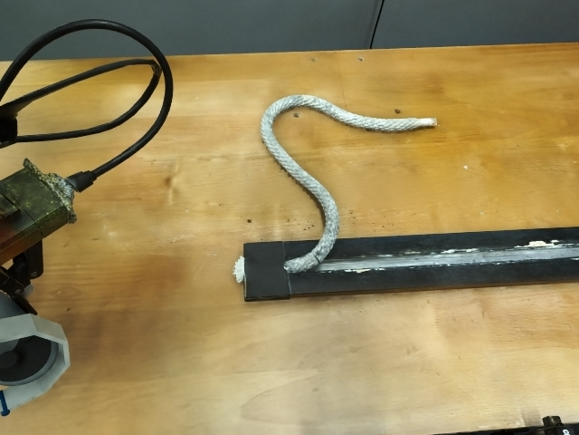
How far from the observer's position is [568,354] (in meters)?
0.448

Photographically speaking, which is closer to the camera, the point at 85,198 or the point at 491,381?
the point at 491,381

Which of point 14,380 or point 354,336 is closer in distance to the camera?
point 14,380

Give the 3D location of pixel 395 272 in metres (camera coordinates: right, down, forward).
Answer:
(0.125, 0.064, 0.478)

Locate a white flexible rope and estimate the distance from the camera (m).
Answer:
[383, 124], 0.603 m

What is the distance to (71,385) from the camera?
424 millimetres

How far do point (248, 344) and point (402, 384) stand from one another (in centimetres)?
17.0

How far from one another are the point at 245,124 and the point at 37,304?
1.191ft

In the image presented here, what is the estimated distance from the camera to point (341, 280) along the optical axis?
47.1 cm

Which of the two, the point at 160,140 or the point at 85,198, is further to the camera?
the point at 160,140

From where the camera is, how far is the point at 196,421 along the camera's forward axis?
409mm

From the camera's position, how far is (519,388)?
0.429 m

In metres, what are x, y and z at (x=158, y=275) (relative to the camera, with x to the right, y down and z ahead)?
(-0.158, 0.070, 0.489)

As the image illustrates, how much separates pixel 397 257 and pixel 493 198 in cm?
17.8

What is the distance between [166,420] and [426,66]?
650 millimetres

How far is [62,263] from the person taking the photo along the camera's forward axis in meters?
0.496

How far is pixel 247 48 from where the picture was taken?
885mm

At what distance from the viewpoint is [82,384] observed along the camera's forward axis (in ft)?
1.394

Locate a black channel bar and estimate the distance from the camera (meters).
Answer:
(417, 260), 0.499 meters
